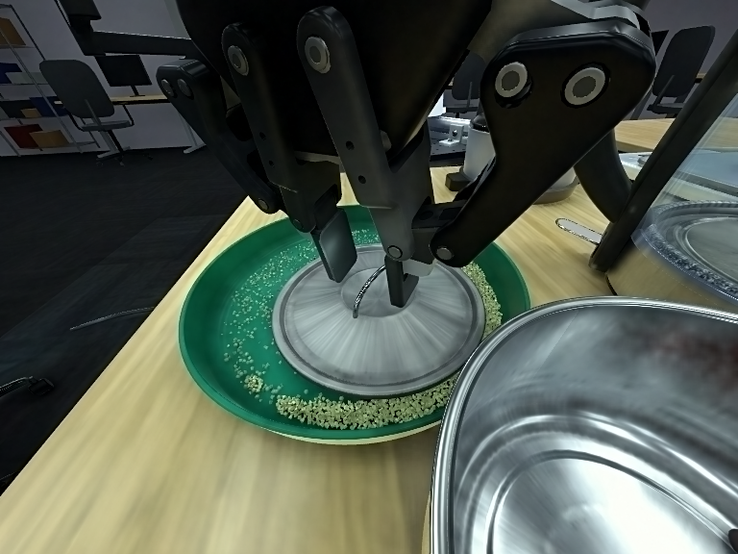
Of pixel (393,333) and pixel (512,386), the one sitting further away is pixel (393,333).
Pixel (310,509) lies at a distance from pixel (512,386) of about 8.2 centimetres.
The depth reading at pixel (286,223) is 20.8 centimetres.
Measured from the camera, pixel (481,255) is 17.5 centimetres away.
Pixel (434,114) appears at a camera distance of 54.9 centimetres.
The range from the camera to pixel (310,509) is 8.4 centimetres.
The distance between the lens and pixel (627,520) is 7.8 centimetres.
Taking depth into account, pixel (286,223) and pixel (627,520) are 22.8 centimetres apart.
